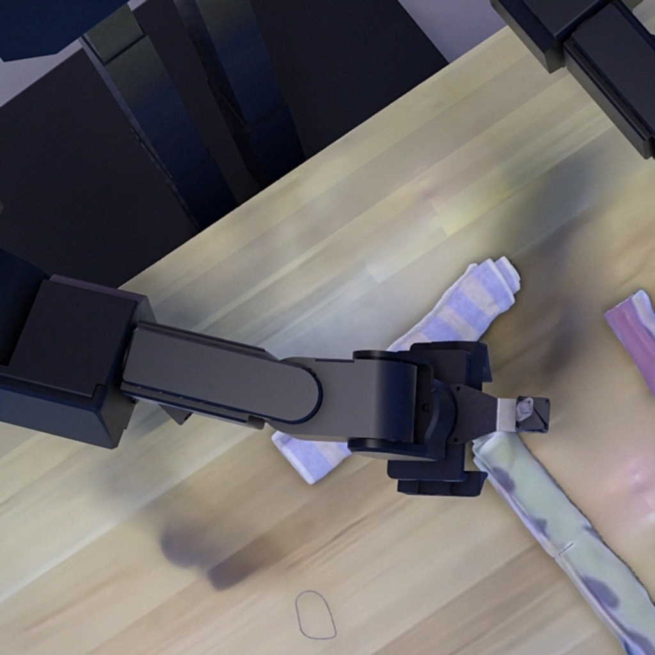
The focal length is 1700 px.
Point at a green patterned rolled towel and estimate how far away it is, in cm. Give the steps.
Location: (494, 449)
Opposite edges: (552, 557), (590, 526)
Size in pixels = sqrt((590 - 552)^2 + (557 - 526)^2) = 49 px
True size: about 4.3 cm
Depth = focal length * true size / size in pixels = 1700 * 4.3 / 49 = 149.2 cm
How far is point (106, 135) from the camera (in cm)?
213.0
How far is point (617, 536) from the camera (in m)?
1.49
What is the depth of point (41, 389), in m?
1.25
